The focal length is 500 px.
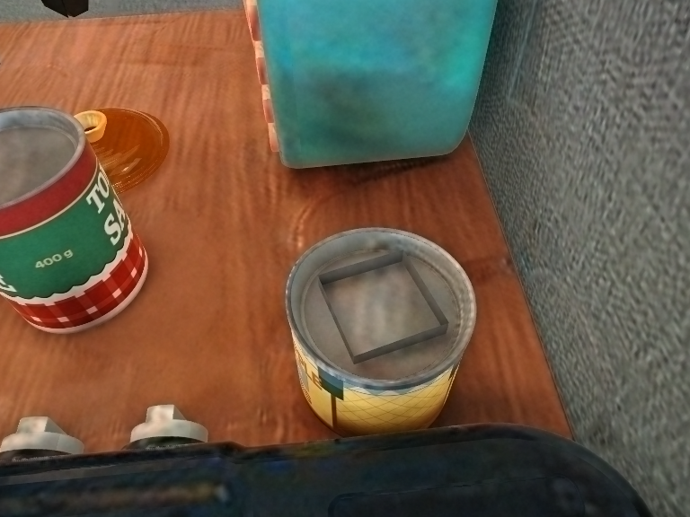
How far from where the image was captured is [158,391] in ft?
0.717

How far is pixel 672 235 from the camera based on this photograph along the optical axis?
15.4 cm

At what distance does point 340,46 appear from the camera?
215mm

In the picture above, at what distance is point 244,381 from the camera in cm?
22.1

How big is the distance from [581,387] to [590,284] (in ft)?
0.151

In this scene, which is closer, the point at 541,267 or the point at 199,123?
the point at 541,267

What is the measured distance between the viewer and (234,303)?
24.6 centimetres

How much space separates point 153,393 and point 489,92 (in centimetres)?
24.6

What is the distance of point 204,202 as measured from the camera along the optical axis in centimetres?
29.0

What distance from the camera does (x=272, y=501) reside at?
152mm

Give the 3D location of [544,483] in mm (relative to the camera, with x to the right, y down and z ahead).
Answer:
(60, 68, 153)

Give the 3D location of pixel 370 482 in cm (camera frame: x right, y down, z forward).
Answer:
(0.8, 6.9, 15.5)

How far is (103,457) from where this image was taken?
0.161 meters

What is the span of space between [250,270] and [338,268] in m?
0.086

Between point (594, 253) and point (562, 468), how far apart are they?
0.083 m

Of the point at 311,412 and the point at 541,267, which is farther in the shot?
the point at 541,267

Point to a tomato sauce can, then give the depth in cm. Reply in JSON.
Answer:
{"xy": [32, 261], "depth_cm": 19.5}

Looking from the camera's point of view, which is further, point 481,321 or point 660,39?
point 481,321
